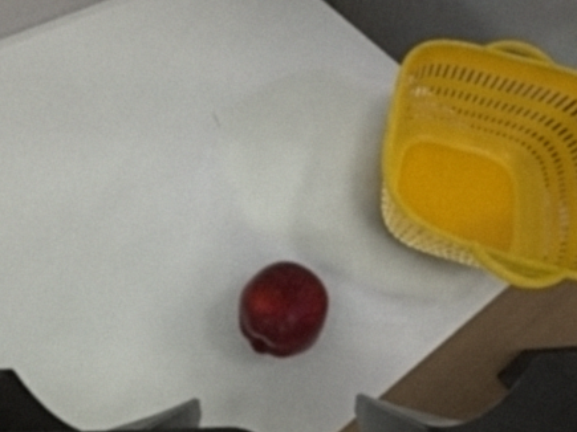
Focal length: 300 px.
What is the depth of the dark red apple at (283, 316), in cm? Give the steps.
True span ≈ 6.8 cm
Endpoints: (283, 261), (283, 359)
Apparent span = 359 − 261 = 98 px
Distance from the camera = focal length × true span / apparent span = 300 × 6.8 / 98 = 20.8 cm
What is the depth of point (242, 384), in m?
0.249
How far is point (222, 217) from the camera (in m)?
0.307
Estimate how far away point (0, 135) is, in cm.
34.3
